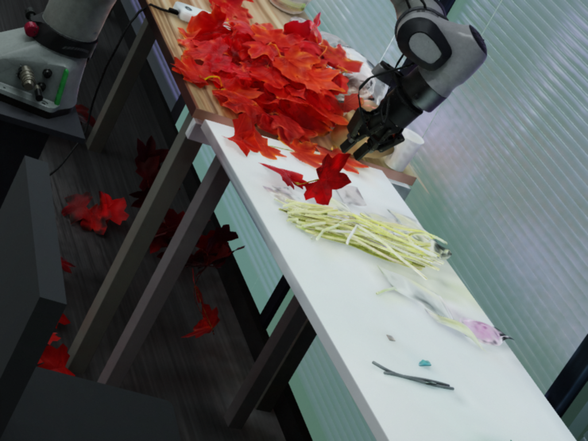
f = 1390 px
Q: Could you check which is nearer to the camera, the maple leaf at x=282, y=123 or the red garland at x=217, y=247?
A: The maple leaf is nearer the lens.
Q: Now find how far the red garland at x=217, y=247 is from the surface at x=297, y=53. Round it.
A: ~3 feet
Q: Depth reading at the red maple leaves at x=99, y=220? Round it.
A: The depth is 13 feet.
